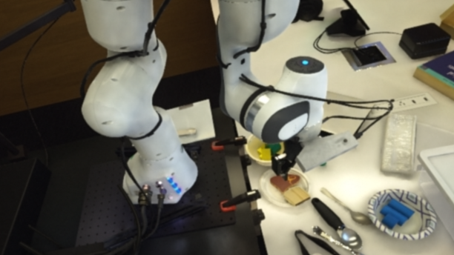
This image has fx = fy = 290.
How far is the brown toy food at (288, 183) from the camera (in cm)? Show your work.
Real size ≈ 8.3 cm
Edges: (272, 185), (298, 182)
Size in pixels = √((298 - 272)² + (185 - 182)²) = 26 px
Depth = focal length · real size / size in pixels = 290 · 8.3 / 26 = 92.6 cm
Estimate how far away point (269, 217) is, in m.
0.90
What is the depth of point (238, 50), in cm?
52.9
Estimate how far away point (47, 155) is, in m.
1.12
